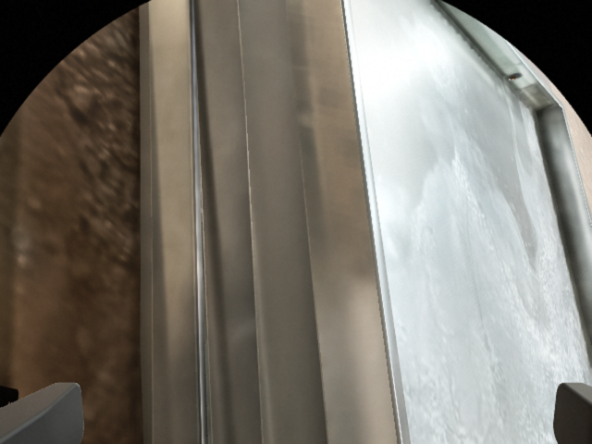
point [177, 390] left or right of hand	left
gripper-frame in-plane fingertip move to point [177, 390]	57 millimetres to the left, 79 millimetres down
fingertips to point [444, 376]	203 millimetres
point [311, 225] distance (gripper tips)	132 millimetres
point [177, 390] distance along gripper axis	157 millimetres
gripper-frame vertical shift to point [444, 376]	81 millimetres down
